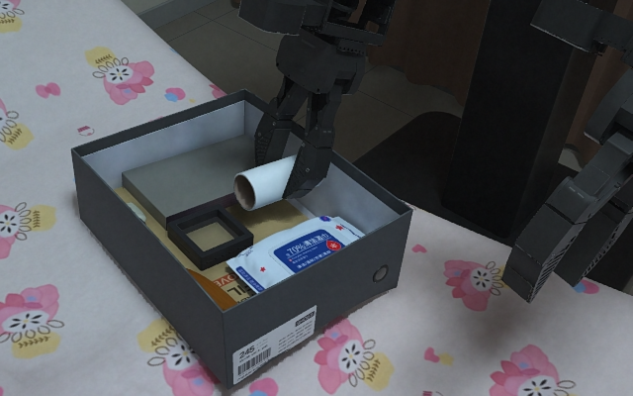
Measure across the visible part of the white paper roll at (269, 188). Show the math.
Physical size ~ 4.3 cm
Edge pixels: (262, 165), (274, 201)
Apparent size = sqrt((274 - 262)**2 + (201 - 165)**2) = 38 px
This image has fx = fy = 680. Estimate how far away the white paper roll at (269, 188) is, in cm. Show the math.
Depth = focal length * physical size / apparent size = 680 * 4.3 / 38 = 76.9 cm
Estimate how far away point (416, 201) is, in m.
1.350
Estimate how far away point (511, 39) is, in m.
1.079
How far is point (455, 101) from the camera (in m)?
2.180
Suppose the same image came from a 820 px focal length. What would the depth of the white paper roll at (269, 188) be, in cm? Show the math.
Depth = focal length * physical size / apparent size = 820 * 4.3 / 38 = 92.8 cm
